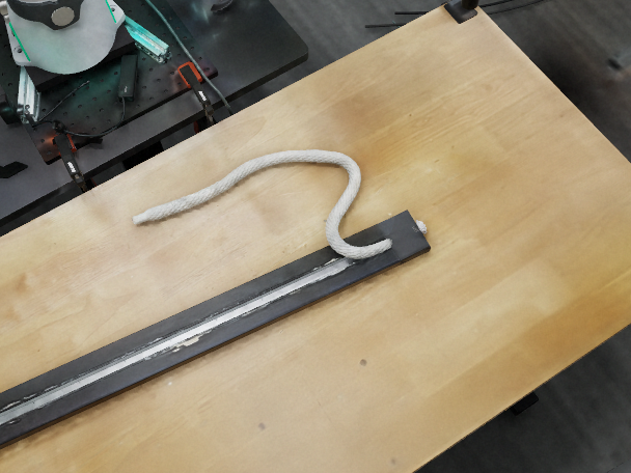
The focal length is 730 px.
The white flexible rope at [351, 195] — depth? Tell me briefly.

Its depth is about 108.4 centimetres.

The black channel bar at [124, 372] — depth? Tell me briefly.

Its depth is about 97.5 centimetres.

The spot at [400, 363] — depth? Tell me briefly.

Its depth is about 99.2 centimetres.

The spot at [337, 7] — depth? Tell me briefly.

Its depth is about 220.9 centimetres.

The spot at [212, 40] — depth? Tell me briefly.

Its depth is about 121.8 centimetres.

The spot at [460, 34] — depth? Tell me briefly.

Its depth is about 122.9 centimetres.

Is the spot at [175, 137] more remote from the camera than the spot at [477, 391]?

yes

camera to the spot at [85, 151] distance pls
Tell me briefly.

Close to 113.5 centimetres.

